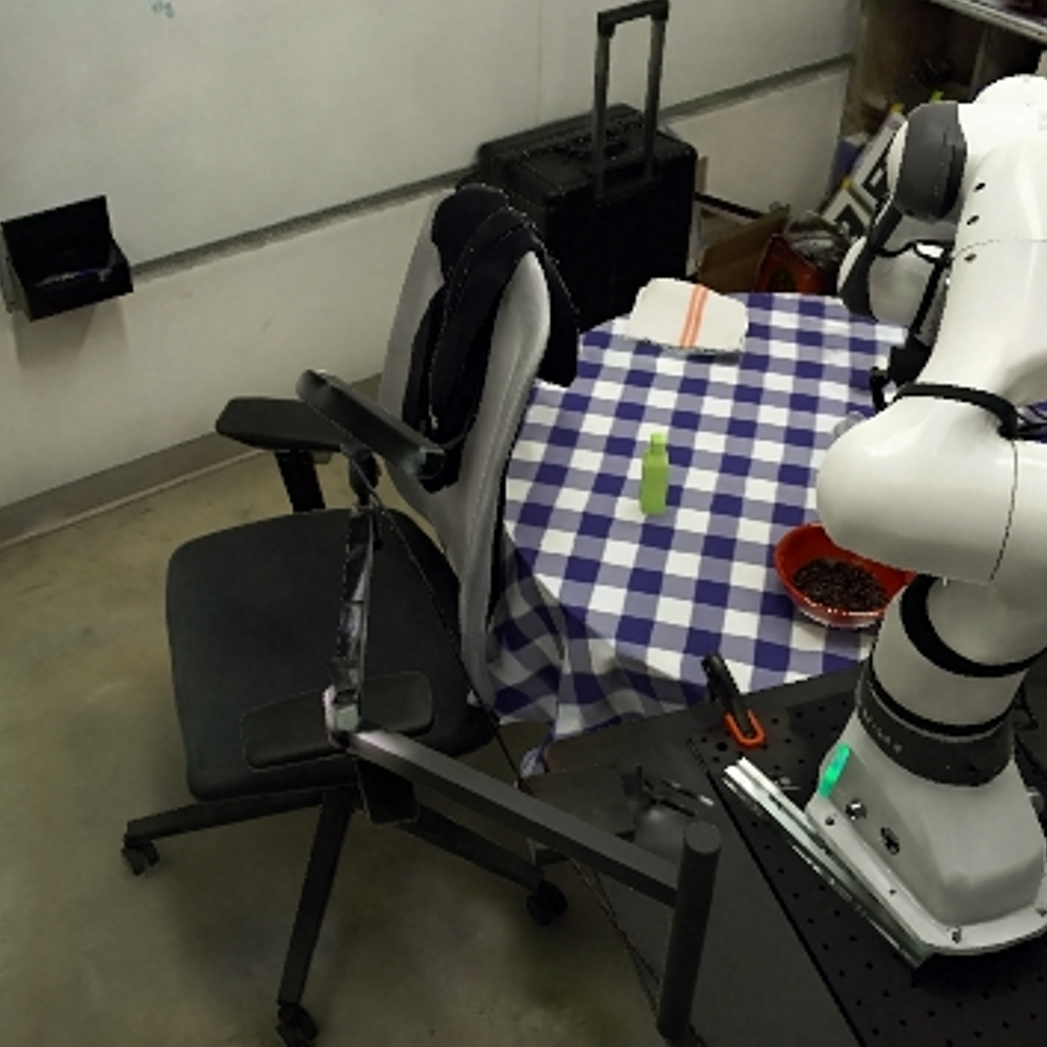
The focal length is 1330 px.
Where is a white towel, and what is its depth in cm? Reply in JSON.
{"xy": [684, 320], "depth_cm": 211.2}
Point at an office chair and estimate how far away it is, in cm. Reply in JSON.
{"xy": [229, 652], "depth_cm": 195.0}
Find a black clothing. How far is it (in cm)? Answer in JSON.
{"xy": [486, 217], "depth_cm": 170.7}
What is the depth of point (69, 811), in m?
2.318
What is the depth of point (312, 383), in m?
1.236
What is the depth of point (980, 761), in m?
1.052
